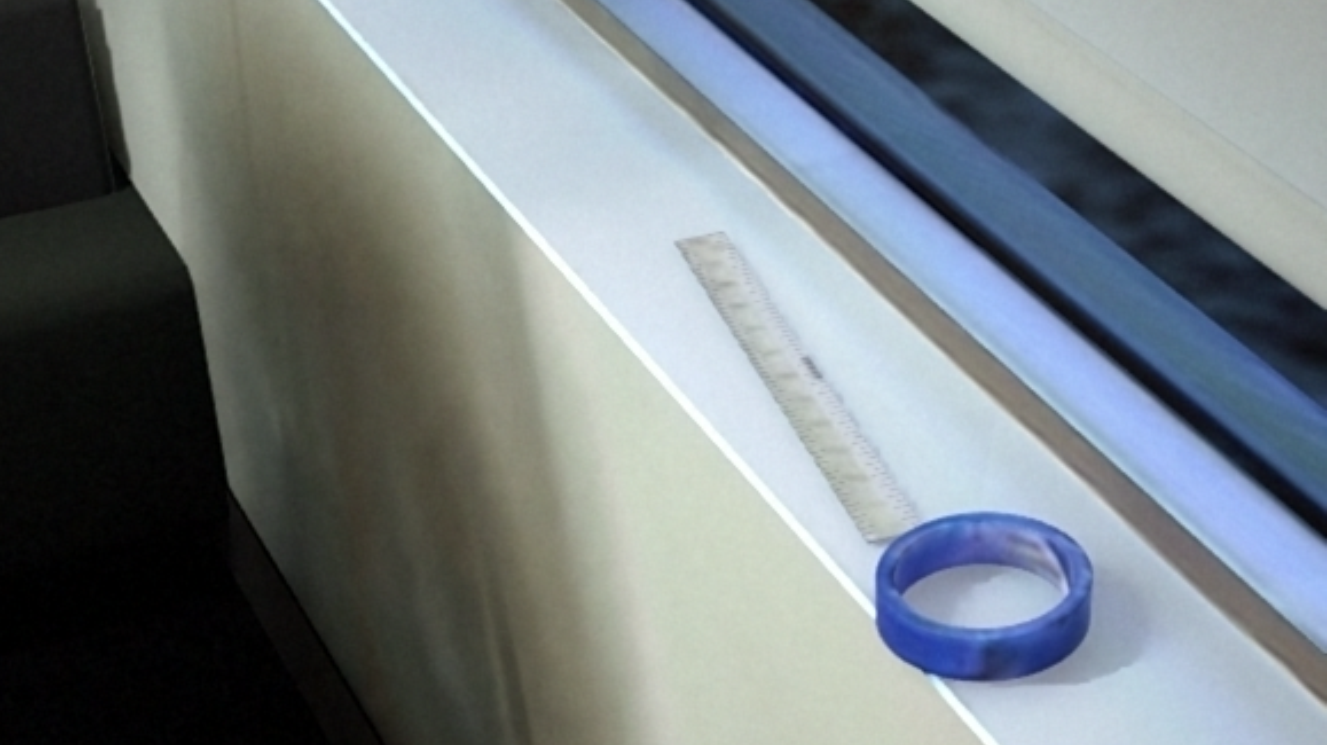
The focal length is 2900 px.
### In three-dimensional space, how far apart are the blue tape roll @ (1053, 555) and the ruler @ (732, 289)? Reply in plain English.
It's about 0.31 metres.

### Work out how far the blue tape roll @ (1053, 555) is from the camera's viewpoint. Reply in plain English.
Somewhere near 1.32 metres.

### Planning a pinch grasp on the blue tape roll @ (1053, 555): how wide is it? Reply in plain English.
0.10 metres

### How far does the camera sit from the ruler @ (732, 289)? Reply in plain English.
Somewhere near 1.57 metres.

